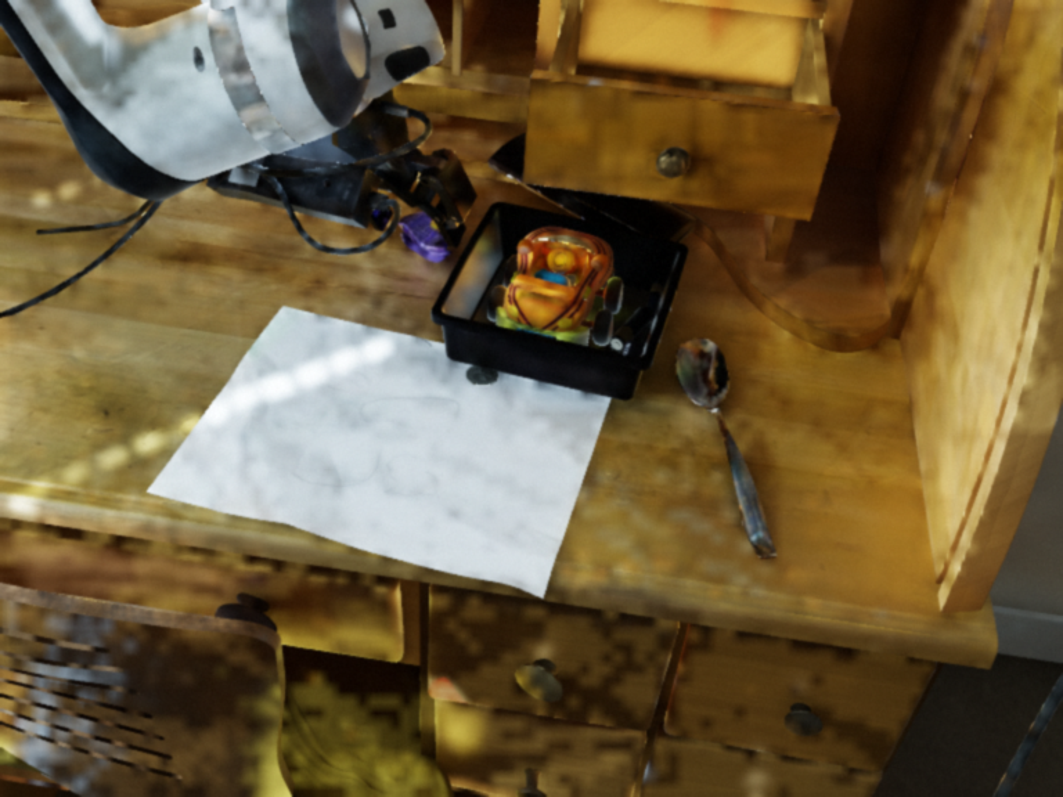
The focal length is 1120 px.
Q: Report the depth value at the metal spoon at (692,377). Answer in inches. Just the number.
A: 34.7
Q: Checking: how far is the white sheet at (400,404) from my camera right now? Answer in inches. Just the number.
A: 32.8
Q: Q: distance between the white sheet at (400,404) and the orange toy car at (559,296)? Answer in inches. Just the number.
A: 5.6
Q: Would you mind estimating how wide the white sheet at (400,404) is? Answer in inches. Just the number.
A: 10.9
